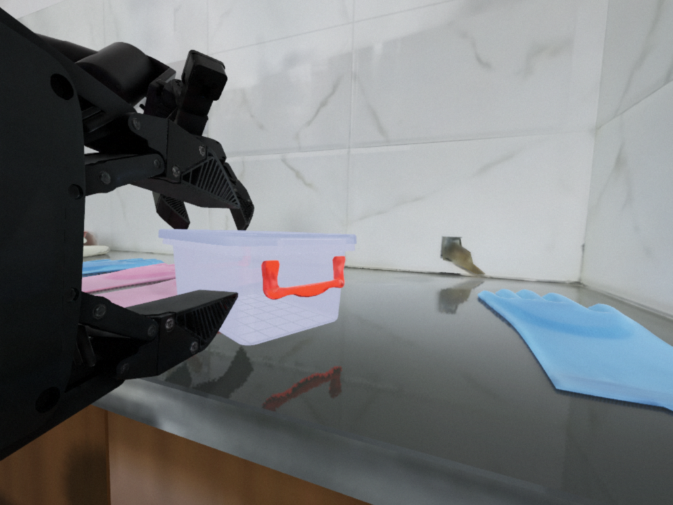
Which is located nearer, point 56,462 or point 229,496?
point 229,496

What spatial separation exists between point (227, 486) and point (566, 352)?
272 mm

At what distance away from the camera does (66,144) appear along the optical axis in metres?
0.064

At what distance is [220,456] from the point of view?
7.42 inches

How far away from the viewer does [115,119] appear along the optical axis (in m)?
0.099

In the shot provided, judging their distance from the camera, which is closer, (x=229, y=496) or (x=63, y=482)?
(x=229, y=496)

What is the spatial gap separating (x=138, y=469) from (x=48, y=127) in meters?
0.262

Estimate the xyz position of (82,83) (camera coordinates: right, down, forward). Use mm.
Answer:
(-77, -51, 87)

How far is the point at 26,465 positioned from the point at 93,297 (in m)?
0.342

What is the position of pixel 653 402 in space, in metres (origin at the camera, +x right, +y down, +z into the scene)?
(0.183, 0.087, 0.166)

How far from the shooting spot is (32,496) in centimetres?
27.1

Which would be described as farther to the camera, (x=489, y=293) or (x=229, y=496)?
(x=489, y=293)

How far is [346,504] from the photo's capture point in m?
0.160

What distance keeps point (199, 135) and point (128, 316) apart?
0.414 metres

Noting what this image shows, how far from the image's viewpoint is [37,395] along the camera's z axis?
60mm

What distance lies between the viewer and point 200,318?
14.6cm

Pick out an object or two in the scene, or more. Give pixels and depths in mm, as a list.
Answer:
- blue glove (574, 362): 215 mm
- pink glove (91, 282): 455 mm

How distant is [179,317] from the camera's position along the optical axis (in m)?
0.132
